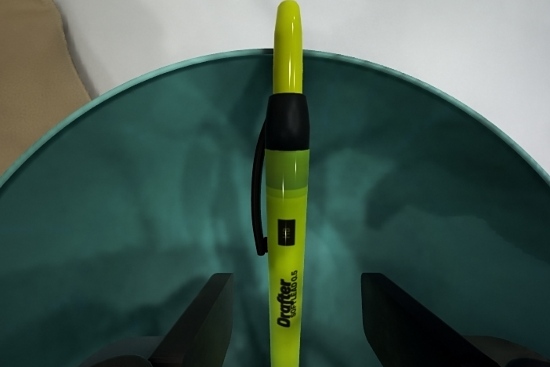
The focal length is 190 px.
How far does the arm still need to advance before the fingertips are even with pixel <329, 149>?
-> 20 millimeters.
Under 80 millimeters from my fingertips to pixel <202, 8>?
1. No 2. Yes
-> 1.
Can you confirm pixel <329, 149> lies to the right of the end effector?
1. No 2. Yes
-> 2.
